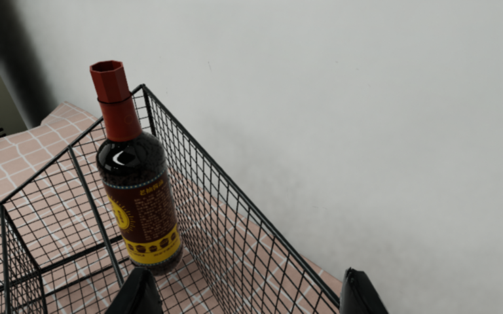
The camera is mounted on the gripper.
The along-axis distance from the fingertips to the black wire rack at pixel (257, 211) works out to 7.2 centimetres.
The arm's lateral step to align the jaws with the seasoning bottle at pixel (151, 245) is 10.4 centimetres to the left.
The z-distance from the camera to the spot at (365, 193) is 31.8 centimetres.
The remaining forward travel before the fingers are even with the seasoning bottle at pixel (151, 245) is 15.5 centimetres.
